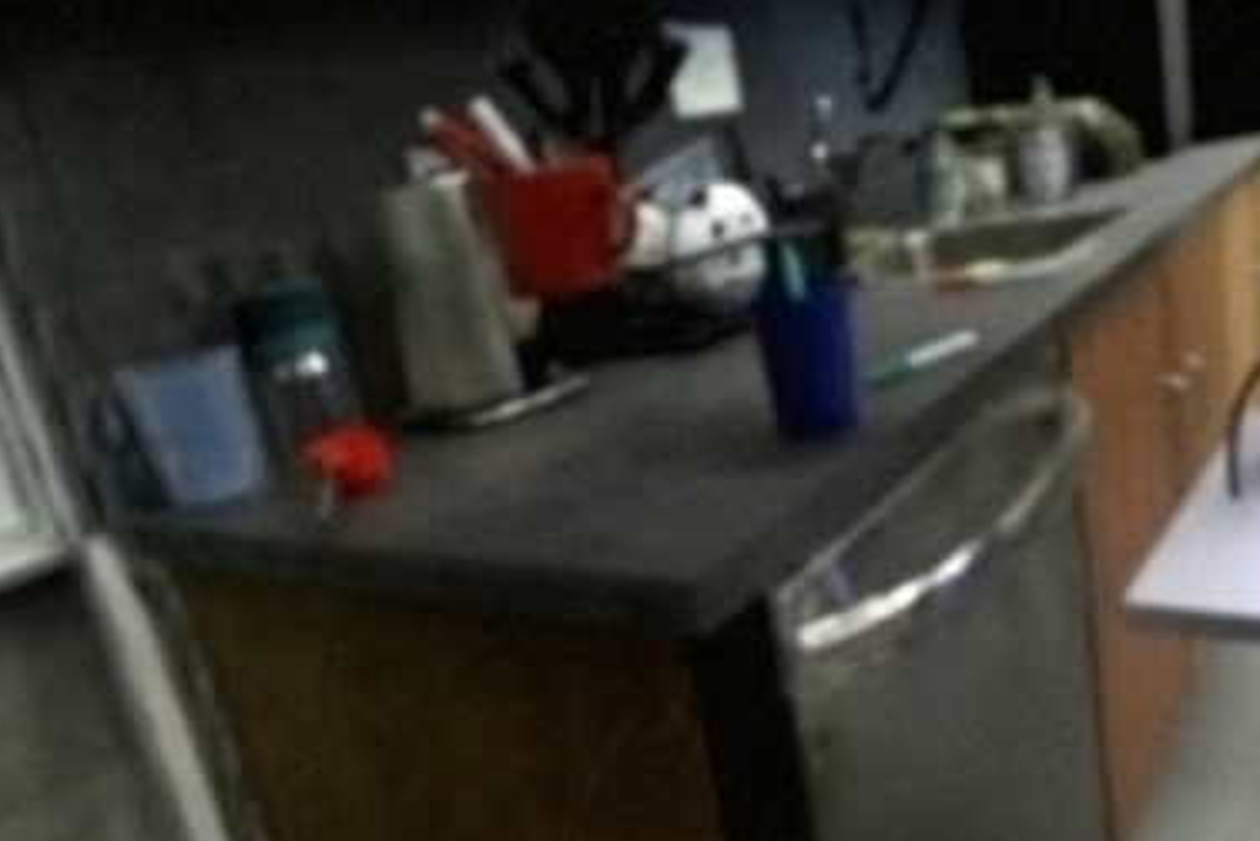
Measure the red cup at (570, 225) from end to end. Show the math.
True size ≈ 10.1 cm
Endpoints: (489, 246), (639, 209)
Size in the image = √((639 − 489)² + (246 − 209)²) = 154 px
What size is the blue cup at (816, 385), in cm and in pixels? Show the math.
True size ≈ 10.1 cm
Endpoints: (798, 295), (826, 435)
Size in the image = √((826 − 798)² + (435 − 295)²) = 143 px
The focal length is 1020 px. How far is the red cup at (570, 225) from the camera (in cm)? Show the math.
Distance = focal length × true size / size in the image = 1020 × 10.1 / 154 = 66.9 cm
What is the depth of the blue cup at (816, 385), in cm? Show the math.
Distance = focal length × true size / size in the image = 1020 × 10.1 / 143 = 72.0 cm
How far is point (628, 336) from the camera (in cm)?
120.7
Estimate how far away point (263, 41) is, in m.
1.004
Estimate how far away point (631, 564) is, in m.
0.563
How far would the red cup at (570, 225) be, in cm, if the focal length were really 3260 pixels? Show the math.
Distance = focal length × true size / size in the image = 3260 × 10.1 / 154 = 213.8 cm
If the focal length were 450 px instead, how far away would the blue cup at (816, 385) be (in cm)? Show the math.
Distance = focal length × true size / size in the image = 450 × 10.1 / 143 = 31.8 cm
